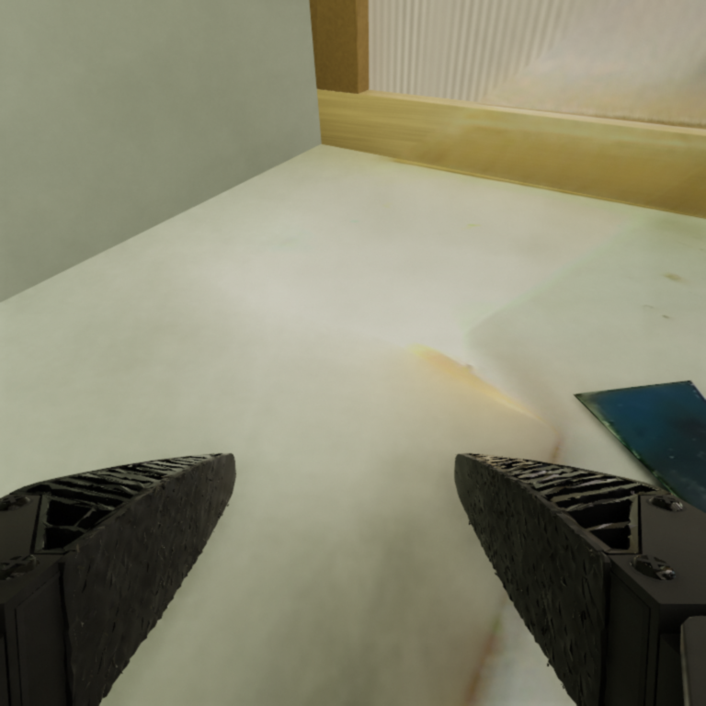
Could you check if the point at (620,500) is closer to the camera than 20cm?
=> Yes.
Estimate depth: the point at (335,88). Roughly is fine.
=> ~41cm.
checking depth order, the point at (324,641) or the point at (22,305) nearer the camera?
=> The point at (324,641).
